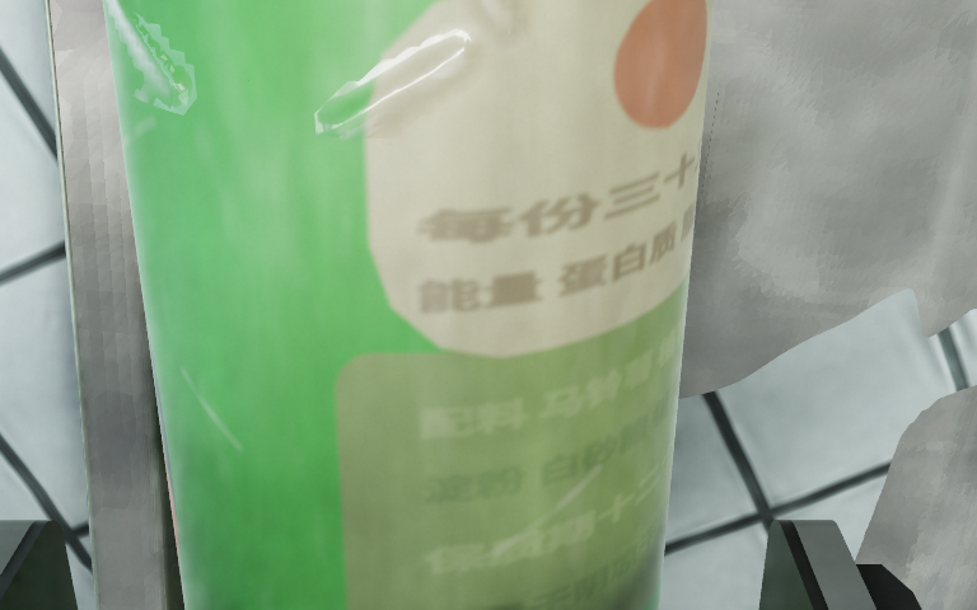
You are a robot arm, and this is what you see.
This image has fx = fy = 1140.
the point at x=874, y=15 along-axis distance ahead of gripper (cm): 4.7
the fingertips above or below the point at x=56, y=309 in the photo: below
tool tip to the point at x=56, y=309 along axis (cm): 4.6
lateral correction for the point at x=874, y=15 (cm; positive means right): 6.4
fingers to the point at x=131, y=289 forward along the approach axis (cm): 3.1
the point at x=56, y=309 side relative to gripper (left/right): left
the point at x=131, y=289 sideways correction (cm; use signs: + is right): -4.3
